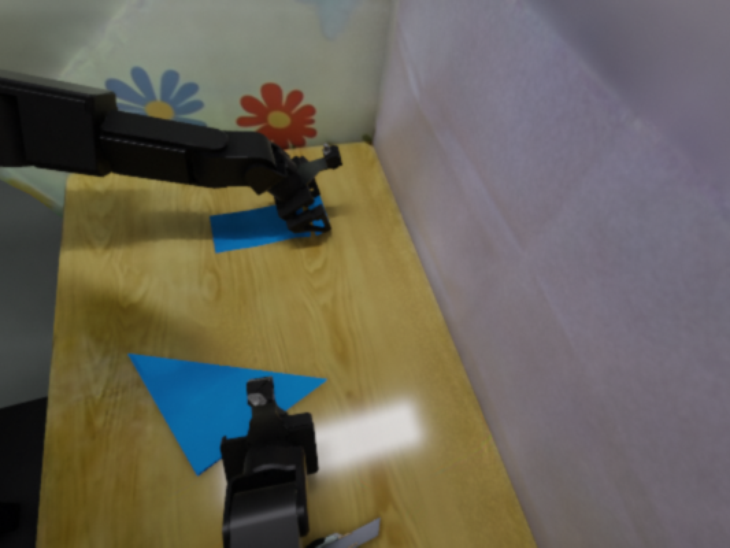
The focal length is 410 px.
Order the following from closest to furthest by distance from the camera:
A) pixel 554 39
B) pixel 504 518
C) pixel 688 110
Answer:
pixel 688 110 < pixel 554 39 < pixel 504 518

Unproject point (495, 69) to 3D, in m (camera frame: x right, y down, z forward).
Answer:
(0.146, -0.229, 0.446)

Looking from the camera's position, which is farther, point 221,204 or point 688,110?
point 221,204

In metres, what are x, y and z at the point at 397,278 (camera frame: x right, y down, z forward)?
(0.060, 0.009, 0.722)

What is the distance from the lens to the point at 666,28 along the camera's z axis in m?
0.264

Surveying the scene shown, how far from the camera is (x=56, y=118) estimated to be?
1.701 feet

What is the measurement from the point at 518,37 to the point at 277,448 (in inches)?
19.36

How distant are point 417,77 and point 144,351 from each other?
0.583m

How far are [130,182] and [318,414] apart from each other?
558 mm

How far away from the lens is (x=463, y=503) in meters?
0.544

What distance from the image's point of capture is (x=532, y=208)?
0.425m

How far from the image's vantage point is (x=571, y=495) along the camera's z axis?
0.430m

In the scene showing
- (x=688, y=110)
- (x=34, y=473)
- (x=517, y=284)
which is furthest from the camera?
(x=34, y=473)

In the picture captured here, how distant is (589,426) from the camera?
0.387 m

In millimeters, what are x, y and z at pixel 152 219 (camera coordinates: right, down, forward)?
(-375, -96, 746)

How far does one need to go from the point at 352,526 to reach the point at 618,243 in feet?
1.510

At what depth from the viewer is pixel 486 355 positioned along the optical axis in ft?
1.859

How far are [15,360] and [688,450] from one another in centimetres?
168.3

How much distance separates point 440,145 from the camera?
0.594 m

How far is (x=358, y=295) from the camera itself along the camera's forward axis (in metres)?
0.699

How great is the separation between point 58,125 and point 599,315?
0.648 m

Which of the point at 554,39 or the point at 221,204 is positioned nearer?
the point at 554,39

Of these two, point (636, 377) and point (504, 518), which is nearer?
point (636, 377)
